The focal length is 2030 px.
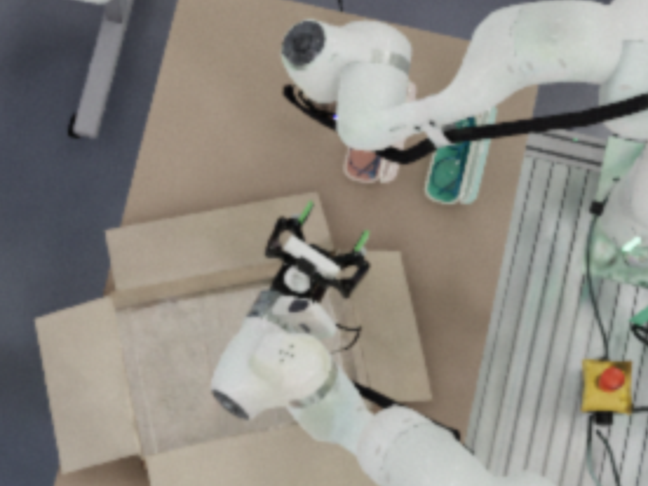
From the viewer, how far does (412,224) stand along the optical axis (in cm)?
319.7

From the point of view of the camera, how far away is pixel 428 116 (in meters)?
2.808

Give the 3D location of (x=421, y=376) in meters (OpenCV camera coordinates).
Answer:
(0.148, 0.203, 3.087)

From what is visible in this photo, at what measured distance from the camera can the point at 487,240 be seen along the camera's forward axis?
10.488 feet

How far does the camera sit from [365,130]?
112.24 inches

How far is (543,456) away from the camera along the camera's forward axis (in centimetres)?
326.0

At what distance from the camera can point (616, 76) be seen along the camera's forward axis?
106.48 inches

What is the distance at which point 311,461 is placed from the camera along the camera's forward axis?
3019 millimetres

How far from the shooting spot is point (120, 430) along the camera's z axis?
2.995 m

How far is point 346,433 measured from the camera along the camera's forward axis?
9.341 ft
